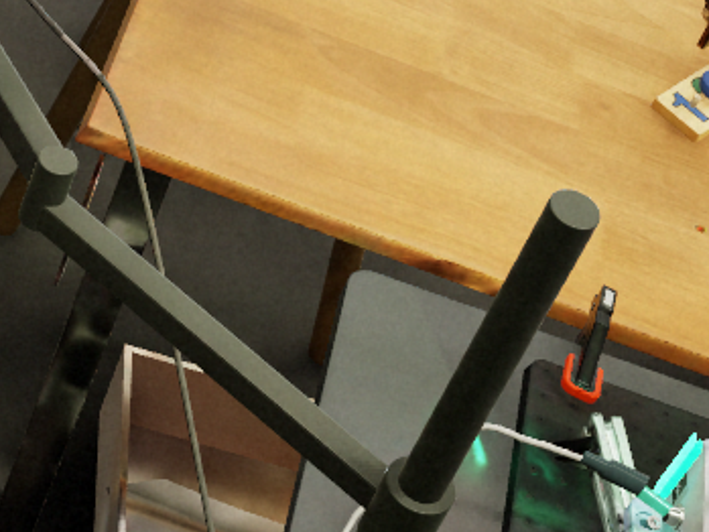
Q: Which is the more faraway one, the spot at (681, 37) or the spot at (561, 350)?
A: spot at (681, 37)
Q: What is the direct line distance between the spot at (159, 17) and the spot at (606, 145)? Give it in feet. Digits only.
A: 1.3
Q: Could you tell me how far apart the spot at (317, 175) and the spot at (368, 5) really are? Give it in feet. Digits only.
A: 0.8
Q: So how far away from us is the spot at (368, 5) in this picture? Give it in feet. Digits only.
A: 7.2
Q: camera to the spot at (606, 145) distance pls
Give it in feet. Digits only.
A: 7.1
Q: Estimate how far from the lens the spot at (159, 17) is. Give it in feet. Digits only.
A: 6.9
Q: Say the depth of the spot at (317, 175). Give it in feet. Digits only.
A: 6.6
Q: If I'm looking through this camera, how far away is the spot at (624, 25)? Give it in feet. Digits only.
A: 7.5
